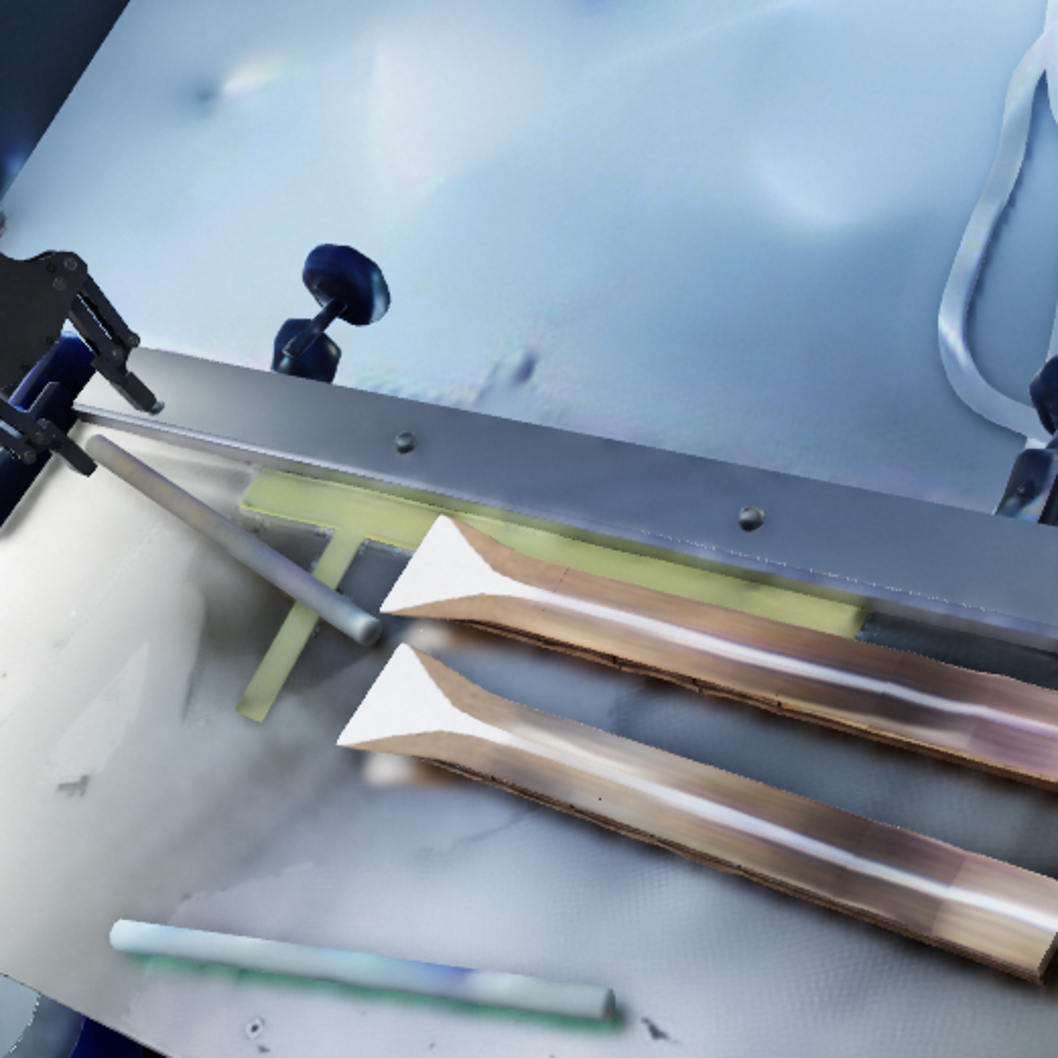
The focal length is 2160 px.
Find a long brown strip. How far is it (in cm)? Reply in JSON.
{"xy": [807, 689], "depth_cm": 79.1}
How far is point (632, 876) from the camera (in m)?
0.800
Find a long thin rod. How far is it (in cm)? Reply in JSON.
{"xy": [163, 496], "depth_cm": 101.7}
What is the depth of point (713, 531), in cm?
85.5
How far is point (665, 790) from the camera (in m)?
0.796
